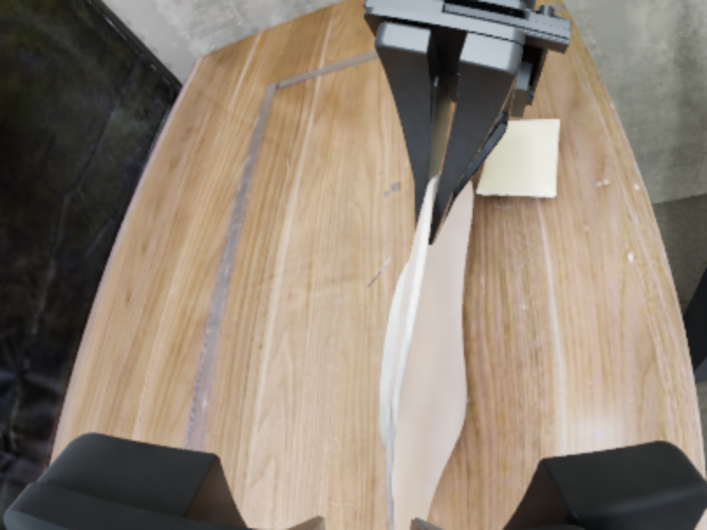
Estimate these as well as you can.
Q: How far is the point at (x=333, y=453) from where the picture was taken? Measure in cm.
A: ~39.6 centimetres
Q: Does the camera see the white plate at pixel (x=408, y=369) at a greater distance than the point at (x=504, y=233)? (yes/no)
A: No
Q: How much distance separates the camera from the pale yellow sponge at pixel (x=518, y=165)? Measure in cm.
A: ~44.3 centimetres
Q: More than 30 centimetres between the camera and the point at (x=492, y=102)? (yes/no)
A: No
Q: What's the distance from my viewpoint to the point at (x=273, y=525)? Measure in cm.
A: ~38.0 centimetres
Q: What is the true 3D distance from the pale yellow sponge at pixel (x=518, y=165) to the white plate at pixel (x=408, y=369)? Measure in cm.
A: ~28.5 centimetres
